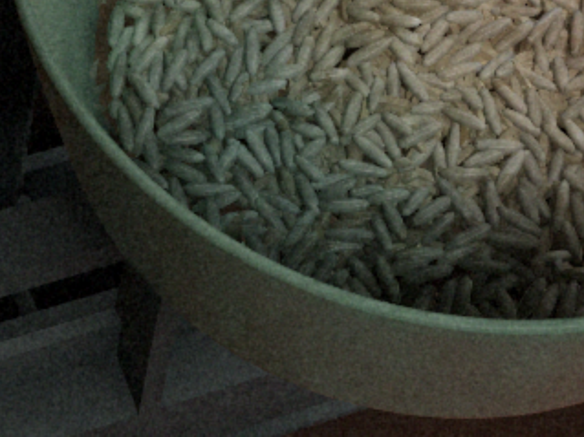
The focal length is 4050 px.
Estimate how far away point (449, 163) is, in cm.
51.8
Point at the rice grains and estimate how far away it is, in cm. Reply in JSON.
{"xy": [489, 128], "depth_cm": 52.0}
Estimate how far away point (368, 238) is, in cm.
51.3
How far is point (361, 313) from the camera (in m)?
0.46
